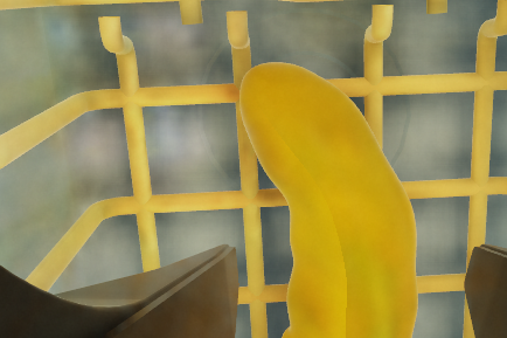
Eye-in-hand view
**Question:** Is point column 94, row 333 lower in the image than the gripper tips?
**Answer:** yes

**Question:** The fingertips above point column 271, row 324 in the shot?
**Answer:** yes

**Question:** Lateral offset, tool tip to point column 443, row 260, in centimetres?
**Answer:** right: 2.6 cm

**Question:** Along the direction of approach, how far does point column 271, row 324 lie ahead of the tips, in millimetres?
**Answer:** 20 mm

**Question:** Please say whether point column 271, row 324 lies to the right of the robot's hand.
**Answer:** no

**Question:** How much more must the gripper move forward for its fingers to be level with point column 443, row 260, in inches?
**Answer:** 1.1 in

